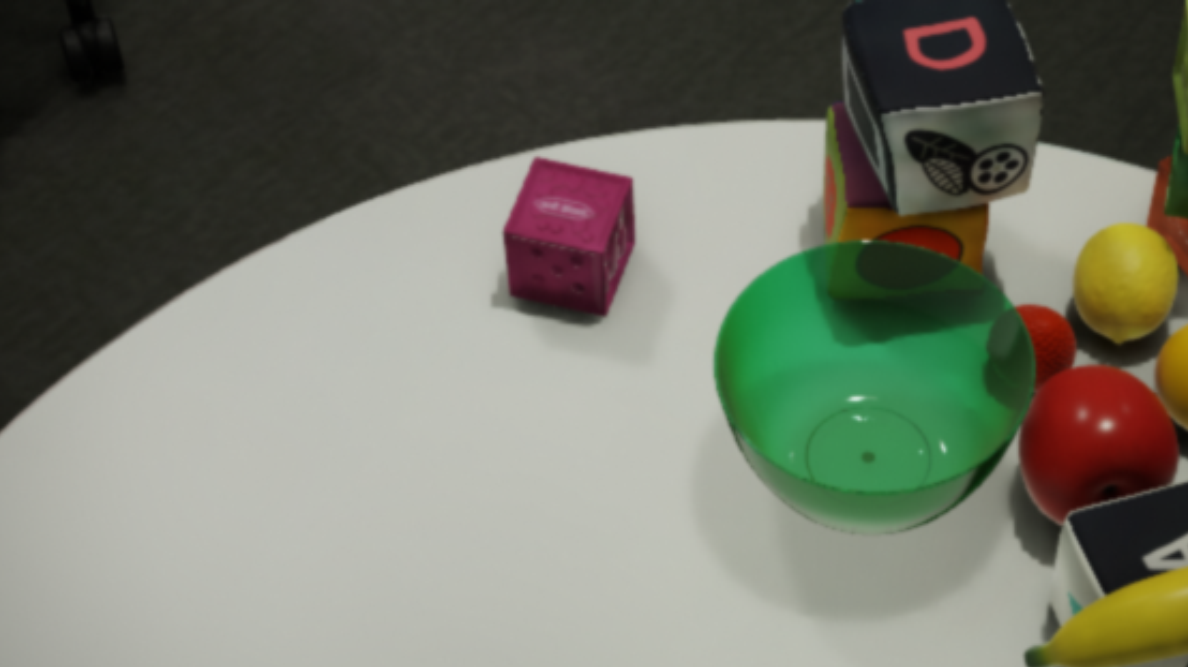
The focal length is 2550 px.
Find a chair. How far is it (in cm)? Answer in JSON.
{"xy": [82, 56], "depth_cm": 241.1}
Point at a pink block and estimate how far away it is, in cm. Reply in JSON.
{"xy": [558, 228], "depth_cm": 130.2}
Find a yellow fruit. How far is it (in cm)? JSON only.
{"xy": [1144, 279], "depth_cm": 127.6}
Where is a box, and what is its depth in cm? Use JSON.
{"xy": [948, 73], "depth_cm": 121.4}
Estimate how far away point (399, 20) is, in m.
2.493
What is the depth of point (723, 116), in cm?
240.8
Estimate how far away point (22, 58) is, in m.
2.473
